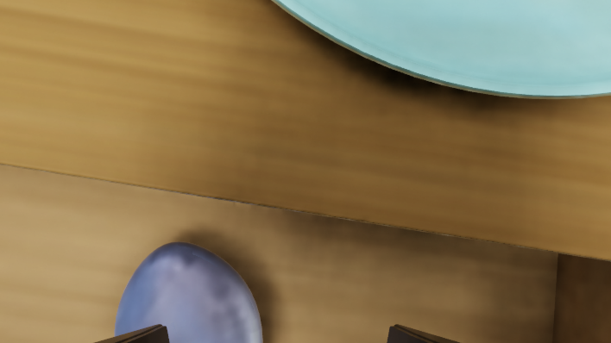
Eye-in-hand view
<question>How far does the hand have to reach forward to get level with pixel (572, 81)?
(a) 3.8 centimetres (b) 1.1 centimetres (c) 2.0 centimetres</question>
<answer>a</answer>
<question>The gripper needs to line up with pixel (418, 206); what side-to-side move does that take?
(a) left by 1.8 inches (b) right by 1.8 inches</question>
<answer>b</answer>
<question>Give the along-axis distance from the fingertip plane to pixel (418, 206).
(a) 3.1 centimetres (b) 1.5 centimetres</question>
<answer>a</answer>
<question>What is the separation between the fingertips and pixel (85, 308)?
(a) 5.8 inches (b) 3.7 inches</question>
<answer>a</answer>
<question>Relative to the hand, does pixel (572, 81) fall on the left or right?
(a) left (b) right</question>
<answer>b</answer>
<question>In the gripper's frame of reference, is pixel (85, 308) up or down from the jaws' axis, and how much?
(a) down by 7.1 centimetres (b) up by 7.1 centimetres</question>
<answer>a</answer>
